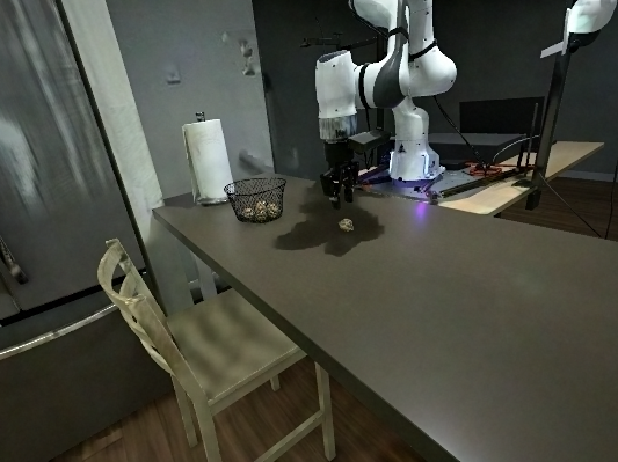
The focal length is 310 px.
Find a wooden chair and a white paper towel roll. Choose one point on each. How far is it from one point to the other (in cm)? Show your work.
Wooden chair: pixel (219, 365), depth ≈ 83.9 cm
White paper towel roll: pixel (209, 154), depth ≈ 112.5 cm
Gap across the image ≈ 66.0 cm
Depth gap = 112.5 - 83.9 = 28.6 cm
Distance = sqrt(gap across the image^2 + depth gap^2) = sqrt(66.0^2 + 28.6^2) = 71.9 cm
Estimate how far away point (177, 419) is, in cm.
138.0
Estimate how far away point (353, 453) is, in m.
1.172
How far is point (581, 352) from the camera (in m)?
0.398
